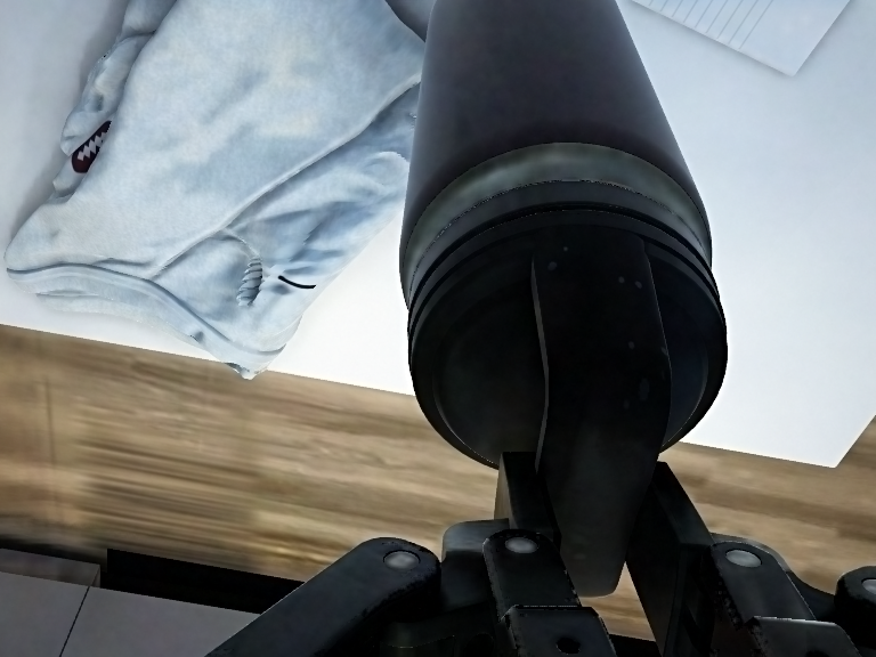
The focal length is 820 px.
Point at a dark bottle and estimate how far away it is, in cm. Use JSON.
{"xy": [473, 138], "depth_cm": 20.9}
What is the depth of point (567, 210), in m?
0.178
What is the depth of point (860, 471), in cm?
170.5
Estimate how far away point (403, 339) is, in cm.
58.9
